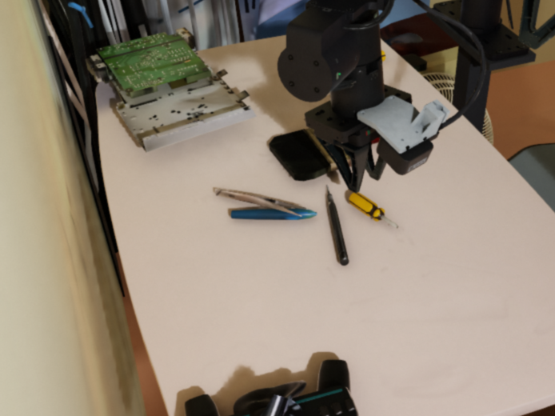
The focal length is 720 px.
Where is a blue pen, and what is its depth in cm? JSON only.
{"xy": [266, 216], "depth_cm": 83.4}
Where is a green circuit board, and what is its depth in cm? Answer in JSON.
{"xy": [171, 58], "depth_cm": 104.2}
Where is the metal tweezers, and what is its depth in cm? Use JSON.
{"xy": [273, 204], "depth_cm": 83.5}
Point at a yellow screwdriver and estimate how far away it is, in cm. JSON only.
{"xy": [366, 210], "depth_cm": 83.0}
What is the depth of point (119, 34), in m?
1.423
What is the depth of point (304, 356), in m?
0.688
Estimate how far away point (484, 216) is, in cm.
83.3
